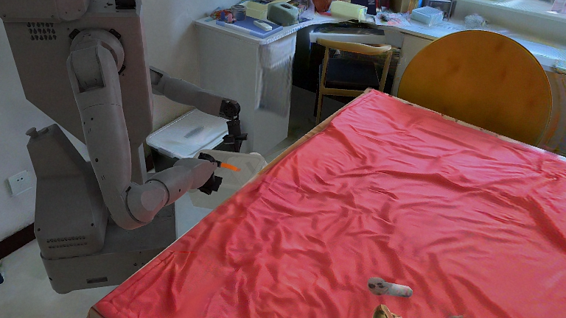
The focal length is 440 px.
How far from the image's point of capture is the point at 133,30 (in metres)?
1.361

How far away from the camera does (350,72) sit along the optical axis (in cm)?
275.4

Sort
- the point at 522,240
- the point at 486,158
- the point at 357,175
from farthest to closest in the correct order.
1. the point at 486,158
2. the point at 357,175
3. the point at 522,240

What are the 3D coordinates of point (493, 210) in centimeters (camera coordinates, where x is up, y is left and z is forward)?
(-19.5, -79.0, 163.5)

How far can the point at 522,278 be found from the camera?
1.372m

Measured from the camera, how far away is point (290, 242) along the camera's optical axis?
1422 mm

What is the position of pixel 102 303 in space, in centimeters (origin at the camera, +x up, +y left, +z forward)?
(-39.7, 49.4, 119.4)

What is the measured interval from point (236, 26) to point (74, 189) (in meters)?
1.149

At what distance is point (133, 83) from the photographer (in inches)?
57.44

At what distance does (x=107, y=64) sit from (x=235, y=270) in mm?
705

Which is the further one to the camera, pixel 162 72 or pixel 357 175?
pixel 162 72

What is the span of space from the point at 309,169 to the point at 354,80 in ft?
3.551

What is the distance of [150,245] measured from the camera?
1.711m

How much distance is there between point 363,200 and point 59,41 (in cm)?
115.4

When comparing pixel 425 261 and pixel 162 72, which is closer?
pixel 425 261

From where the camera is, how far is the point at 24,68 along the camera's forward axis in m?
1.354

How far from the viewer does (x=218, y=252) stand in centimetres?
136.9
